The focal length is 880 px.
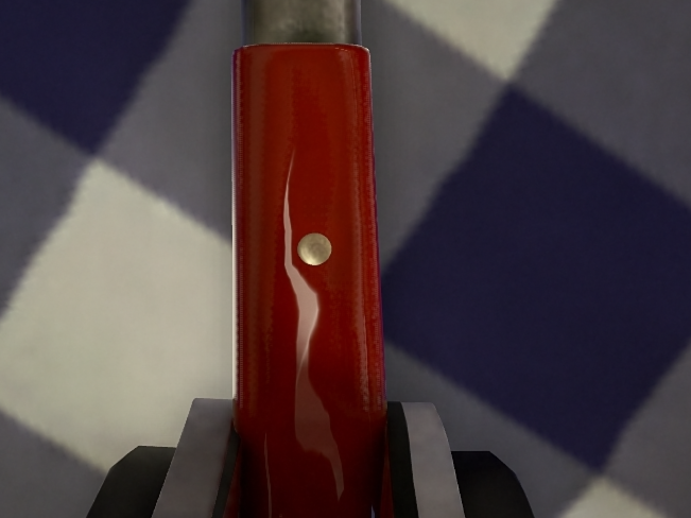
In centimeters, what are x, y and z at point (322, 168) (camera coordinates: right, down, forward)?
(-0.2, -0.9, 8.5)

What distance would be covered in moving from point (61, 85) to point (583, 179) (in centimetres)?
7.5

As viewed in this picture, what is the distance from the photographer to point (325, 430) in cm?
8.7

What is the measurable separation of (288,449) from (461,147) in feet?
0.183

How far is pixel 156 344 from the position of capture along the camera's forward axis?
129 millimetres

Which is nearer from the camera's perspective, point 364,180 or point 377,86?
point 364,180

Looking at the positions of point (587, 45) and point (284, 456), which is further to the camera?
point (587, 45)

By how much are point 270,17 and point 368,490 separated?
0.157 feet

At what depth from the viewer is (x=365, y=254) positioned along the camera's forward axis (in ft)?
0.286

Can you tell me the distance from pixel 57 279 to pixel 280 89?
0.060 meters

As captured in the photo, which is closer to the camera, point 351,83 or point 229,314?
point 351,83

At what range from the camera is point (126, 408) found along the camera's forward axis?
0.131 m

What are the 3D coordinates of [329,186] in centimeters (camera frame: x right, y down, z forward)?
(-0.2, -0.7, 8.5)

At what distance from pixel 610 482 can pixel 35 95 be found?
0.101m

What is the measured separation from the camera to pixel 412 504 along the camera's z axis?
76 mm

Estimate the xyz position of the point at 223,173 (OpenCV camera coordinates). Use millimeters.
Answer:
(-17, -12, 125)

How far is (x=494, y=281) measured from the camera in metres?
0.128

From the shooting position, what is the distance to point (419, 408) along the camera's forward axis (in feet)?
0.313

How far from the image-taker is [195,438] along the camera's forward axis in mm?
86

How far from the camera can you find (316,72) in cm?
8.4
